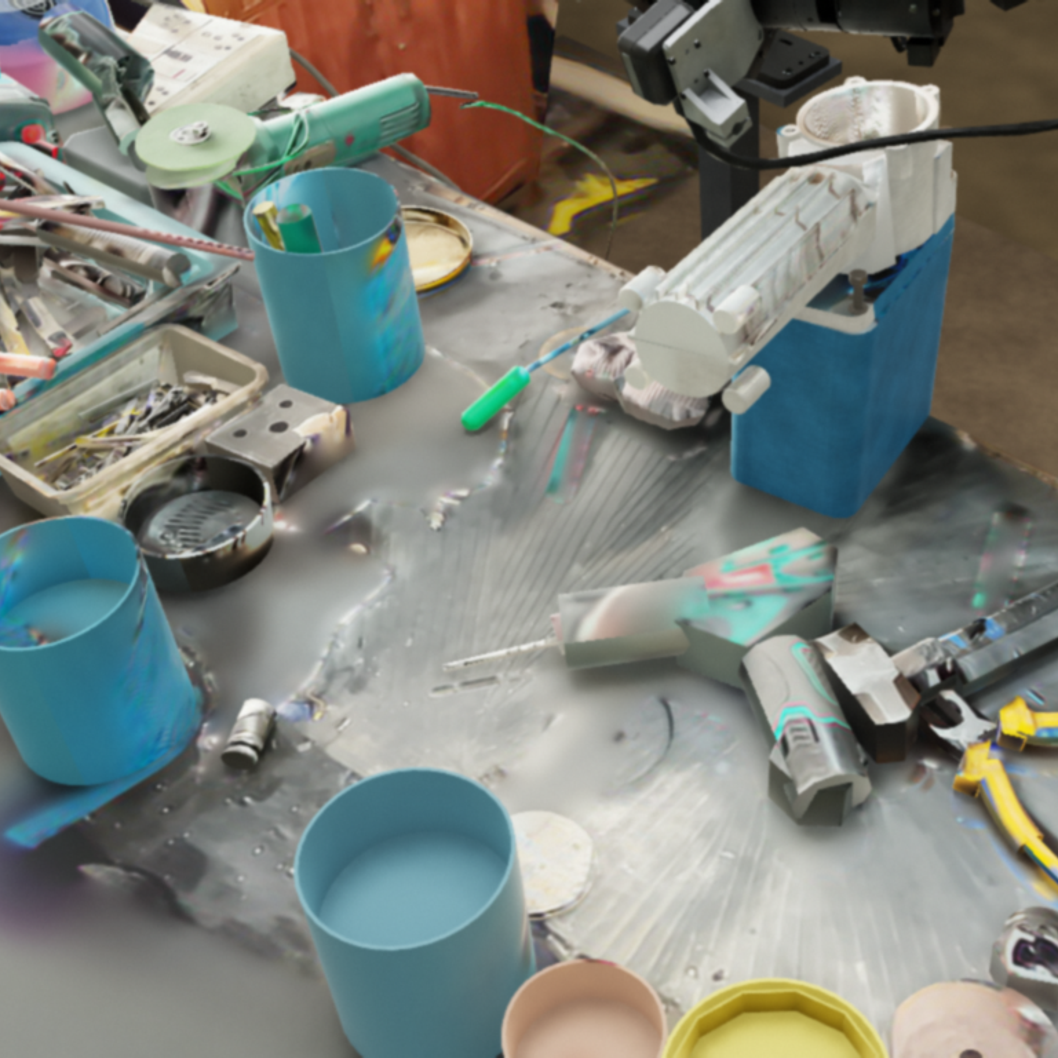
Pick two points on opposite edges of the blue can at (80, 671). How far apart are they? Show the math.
True span ≈ 15.7 cm
Endpoints: (24, 524), (121, 777)
Apparent span = √((121 - 24)² + (777 - 524)²) = 271 px
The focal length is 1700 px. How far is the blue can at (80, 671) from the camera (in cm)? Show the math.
Depth = focal length · true span / apparent span = 1700 · 15.7 / 271 = 98.5 cm
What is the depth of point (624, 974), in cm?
80.7
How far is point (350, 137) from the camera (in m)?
1.43
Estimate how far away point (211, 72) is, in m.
1.48
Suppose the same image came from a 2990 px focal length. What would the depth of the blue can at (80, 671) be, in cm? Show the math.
Depth = focal length · true span / apparent span = 2990 · 15.7 / 271 = 173.2 cm
